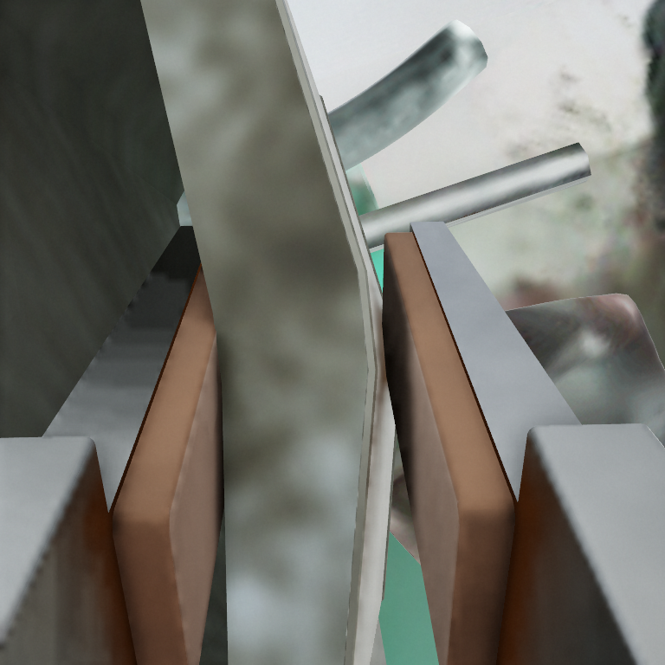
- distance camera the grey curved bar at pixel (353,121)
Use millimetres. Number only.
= 166
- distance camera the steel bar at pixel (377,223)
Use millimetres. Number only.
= 166
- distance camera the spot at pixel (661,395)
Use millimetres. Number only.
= 144
